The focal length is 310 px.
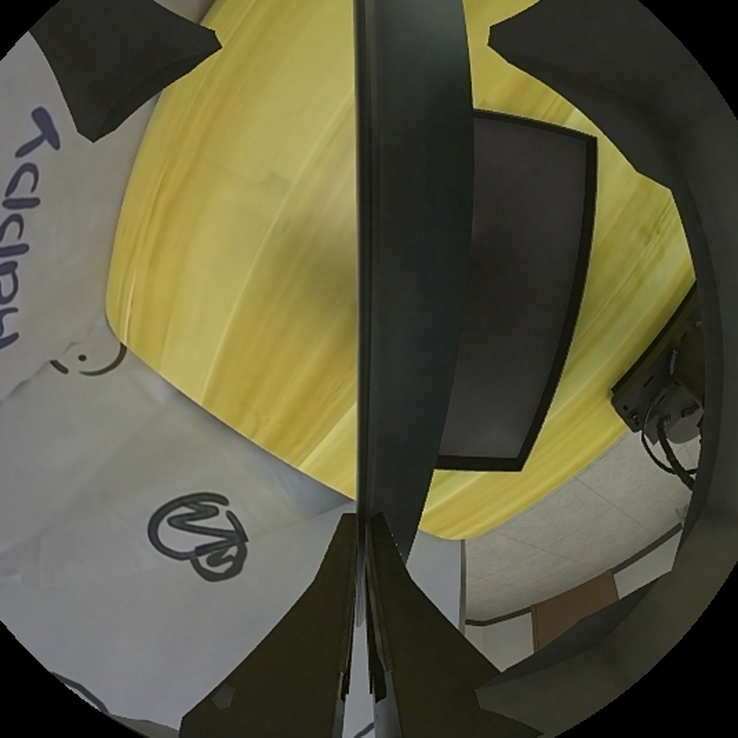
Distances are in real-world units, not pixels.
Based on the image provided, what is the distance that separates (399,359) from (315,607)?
55 millimetres

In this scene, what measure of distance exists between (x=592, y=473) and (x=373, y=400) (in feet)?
5.95

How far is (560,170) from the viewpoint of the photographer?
0.16 m

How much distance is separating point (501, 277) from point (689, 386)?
0.21m

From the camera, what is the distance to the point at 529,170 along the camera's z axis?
16.8cm

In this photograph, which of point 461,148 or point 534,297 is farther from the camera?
point 534,297

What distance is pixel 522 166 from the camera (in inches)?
6.59

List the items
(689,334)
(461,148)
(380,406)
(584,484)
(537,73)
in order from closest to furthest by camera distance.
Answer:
(537,73)
(461,148)
(380,406)
(689,334)
(584,484)

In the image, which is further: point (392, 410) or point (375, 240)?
point (392, 410)

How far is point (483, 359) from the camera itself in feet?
0.82

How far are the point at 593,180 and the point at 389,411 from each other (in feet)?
0.75

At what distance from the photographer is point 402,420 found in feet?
0.24

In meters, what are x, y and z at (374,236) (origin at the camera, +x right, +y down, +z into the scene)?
(0.001, -0.021, 0.045)

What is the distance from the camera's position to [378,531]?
0.259 feet

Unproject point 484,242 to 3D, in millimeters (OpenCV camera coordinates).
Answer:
(87, -91, 202)

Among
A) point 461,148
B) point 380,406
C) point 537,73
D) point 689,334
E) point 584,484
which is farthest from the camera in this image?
point 584,484

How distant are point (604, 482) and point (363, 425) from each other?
1.95 meters

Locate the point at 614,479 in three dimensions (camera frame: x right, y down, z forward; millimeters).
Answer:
(1408, 664, 1304)

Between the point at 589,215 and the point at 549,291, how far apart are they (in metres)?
0.07

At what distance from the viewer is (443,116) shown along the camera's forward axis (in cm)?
4.1

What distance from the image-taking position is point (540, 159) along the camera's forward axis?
162 millimetres

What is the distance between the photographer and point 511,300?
0.22 meters

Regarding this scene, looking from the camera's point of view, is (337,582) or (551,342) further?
(551,342)
